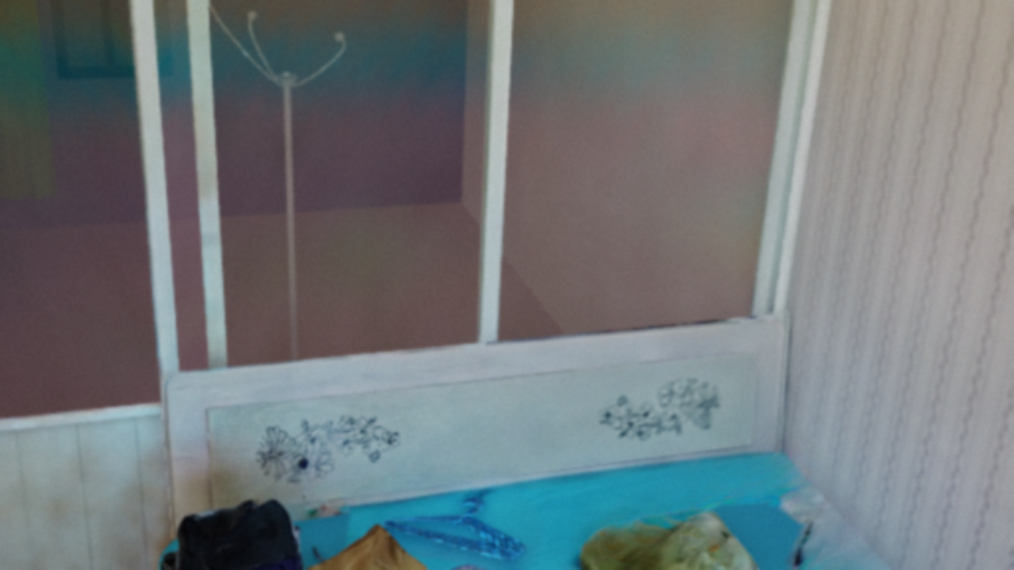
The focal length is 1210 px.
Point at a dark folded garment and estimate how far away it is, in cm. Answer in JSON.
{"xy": [217, 534], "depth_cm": 281.2}
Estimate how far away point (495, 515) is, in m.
3.400
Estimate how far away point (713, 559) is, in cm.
310.0
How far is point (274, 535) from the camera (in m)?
2.812
